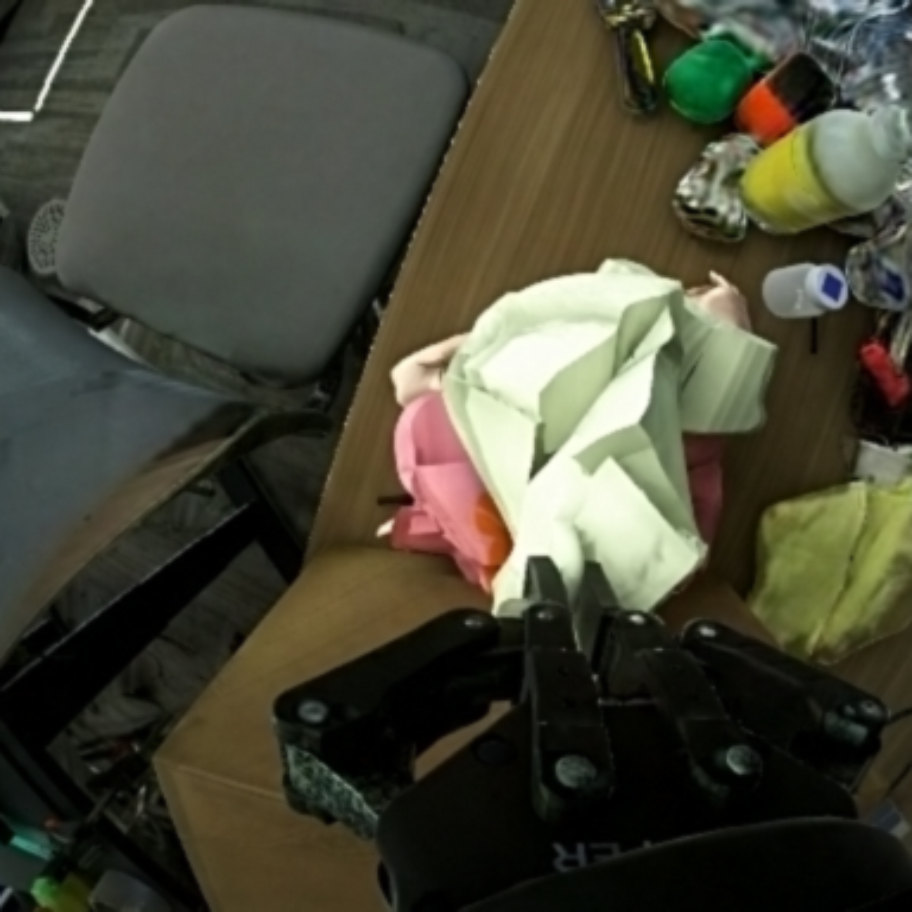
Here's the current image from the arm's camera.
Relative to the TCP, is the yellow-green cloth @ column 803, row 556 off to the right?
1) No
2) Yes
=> 2
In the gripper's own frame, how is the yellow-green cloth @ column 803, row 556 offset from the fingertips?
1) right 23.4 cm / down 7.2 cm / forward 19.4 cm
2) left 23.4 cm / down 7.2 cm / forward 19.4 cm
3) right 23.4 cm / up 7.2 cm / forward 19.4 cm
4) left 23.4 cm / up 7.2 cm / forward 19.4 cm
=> 1
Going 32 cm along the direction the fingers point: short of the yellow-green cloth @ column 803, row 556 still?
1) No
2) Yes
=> 1
